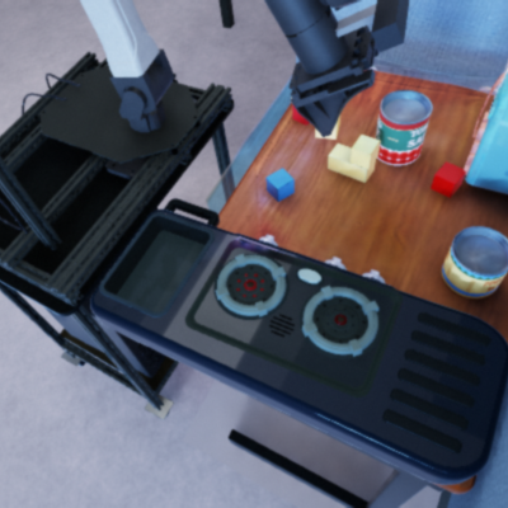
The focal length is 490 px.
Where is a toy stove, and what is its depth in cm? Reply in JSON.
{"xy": [319, 361], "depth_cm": 52.7}
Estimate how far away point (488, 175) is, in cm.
61.2
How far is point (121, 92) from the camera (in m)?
0.73
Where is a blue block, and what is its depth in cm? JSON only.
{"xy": [283, 179], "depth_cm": 69.2}
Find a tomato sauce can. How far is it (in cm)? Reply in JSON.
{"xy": [407, 109], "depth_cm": 67.0}
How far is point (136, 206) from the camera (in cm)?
74.0
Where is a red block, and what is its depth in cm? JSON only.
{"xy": [451, 177], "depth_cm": 64.6}
